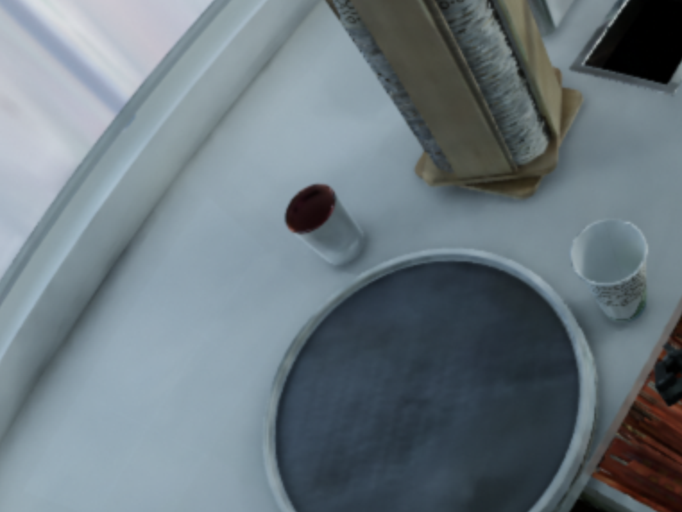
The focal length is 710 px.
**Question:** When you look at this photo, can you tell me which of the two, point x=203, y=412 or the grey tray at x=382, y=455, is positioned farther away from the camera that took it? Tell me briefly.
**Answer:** Point x=203, y=412, I'd say.

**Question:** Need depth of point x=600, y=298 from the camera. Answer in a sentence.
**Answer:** The depth is 79.1 centimetres.

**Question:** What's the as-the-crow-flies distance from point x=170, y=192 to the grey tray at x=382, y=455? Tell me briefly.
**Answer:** About 80.9 centimetres, straight-line.

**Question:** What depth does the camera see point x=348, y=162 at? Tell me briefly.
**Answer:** Somewhere near 123.8 centimetres.

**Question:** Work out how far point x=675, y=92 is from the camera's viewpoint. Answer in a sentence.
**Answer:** That's 98.3 centimetres.

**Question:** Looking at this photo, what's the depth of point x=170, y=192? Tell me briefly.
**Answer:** Somewhere near 146.3 centimetres.

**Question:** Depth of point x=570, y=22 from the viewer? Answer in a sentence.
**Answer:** I'd estimate 116.8 centimetres.

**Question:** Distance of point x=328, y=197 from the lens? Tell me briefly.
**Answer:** Close to 109.4 centimetres.

